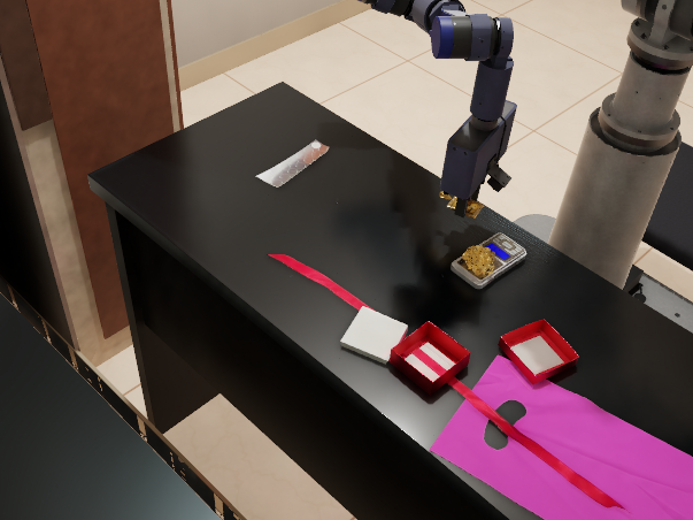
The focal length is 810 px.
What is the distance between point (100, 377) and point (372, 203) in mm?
872

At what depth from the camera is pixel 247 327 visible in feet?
4.16

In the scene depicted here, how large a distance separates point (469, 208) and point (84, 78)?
2.518 feet

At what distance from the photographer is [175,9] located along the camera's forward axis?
2.67 metres

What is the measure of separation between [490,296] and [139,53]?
0.85 m

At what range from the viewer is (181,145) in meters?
1.43

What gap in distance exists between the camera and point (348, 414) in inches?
45.98

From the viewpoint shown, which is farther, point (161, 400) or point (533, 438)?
point (161, 400)

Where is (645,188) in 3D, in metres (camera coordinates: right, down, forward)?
(0.522, -0.125, 1.401)

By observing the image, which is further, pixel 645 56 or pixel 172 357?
pixel 172 357

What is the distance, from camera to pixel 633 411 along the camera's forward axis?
1067mm

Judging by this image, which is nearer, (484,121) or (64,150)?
(484,121)

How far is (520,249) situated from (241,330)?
0.46 m

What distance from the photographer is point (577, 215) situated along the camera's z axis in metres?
1.49

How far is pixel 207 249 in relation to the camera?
1.24 metres

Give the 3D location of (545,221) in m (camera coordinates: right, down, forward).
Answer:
(0.490, -0.095, 1.982)

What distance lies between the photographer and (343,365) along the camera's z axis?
109.7cm
